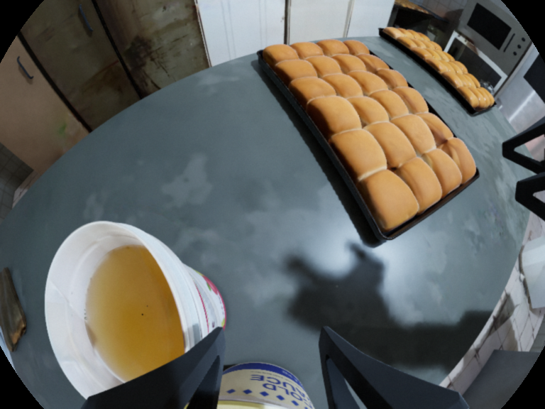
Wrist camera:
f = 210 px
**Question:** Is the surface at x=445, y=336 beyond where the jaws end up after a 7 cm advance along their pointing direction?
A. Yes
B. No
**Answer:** A

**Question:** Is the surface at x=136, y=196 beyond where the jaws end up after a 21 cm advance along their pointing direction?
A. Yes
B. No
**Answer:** A

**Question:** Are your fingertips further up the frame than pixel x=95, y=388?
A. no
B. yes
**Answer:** B

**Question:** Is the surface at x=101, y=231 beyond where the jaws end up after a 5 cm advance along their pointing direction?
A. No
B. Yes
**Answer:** B

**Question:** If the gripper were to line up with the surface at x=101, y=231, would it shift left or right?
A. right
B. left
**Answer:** B

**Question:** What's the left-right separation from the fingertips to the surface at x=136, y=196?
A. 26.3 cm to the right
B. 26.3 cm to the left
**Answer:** B

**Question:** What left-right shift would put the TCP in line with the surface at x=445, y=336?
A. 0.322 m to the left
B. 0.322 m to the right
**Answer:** B

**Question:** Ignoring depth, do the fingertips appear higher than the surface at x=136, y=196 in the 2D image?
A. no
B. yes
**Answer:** A

